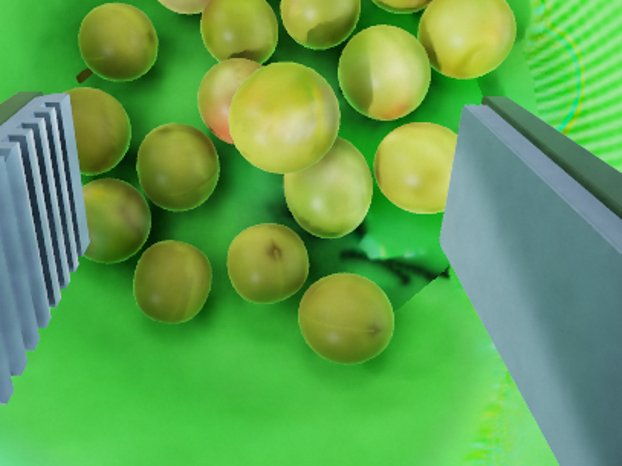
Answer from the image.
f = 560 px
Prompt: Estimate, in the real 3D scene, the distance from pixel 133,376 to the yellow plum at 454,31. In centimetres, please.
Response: 16.8 cm.

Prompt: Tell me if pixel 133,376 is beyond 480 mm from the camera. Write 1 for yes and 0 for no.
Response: 0

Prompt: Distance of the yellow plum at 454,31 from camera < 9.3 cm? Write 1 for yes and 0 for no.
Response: 0

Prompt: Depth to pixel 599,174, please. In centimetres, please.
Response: 5.8 cm.

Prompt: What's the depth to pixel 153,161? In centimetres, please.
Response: 19.5 cm.

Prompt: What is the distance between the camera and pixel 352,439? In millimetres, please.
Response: 187 mm.

